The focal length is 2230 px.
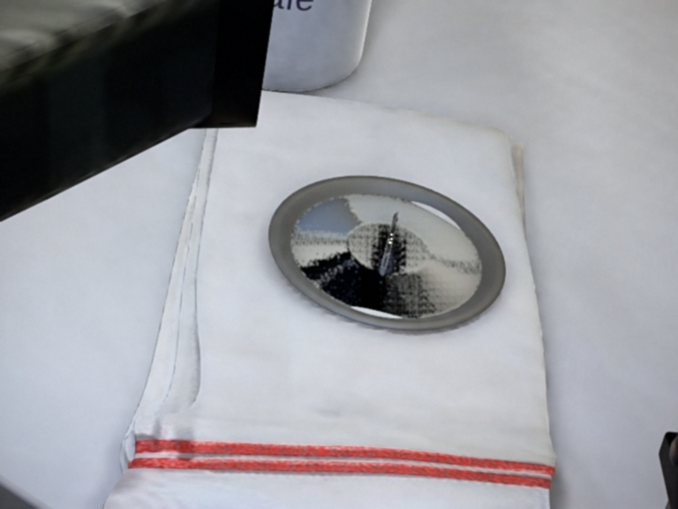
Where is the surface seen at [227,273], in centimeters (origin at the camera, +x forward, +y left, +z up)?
(90.1, 4.5, -0.8)

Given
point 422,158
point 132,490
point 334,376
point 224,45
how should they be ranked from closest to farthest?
point 224,45 < point 132,490 < point 334,376 < point 422,158

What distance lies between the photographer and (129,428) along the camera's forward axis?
0.831m

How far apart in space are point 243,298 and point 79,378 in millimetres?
78

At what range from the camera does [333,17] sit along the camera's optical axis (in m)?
1.004

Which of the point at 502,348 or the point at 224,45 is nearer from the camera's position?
the point at 224,45

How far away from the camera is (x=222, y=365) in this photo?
856 millimetres

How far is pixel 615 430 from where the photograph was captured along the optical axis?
87.2 cm

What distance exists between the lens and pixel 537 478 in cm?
79.9

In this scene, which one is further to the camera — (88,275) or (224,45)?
(88,275)

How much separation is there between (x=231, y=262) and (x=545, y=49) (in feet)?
0.826

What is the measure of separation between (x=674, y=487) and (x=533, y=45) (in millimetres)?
514

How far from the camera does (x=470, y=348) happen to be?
34.91 inches

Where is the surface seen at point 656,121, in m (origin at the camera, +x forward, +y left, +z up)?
(1.049, -0.149, 0.063)

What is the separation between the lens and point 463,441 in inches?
32.59

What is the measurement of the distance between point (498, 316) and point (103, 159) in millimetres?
578

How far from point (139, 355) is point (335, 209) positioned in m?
0.119

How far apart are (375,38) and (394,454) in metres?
0.320

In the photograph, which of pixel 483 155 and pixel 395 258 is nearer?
pixel 395 258

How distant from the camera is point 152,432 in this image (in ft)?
2.661

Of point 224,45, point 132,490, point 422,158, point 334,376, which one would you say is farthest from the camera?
point 422,158

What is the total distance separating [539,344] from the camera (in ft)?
2.942

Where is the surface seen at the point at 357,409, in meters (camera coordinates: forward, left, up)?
(0.842, -0.007, -0.058)
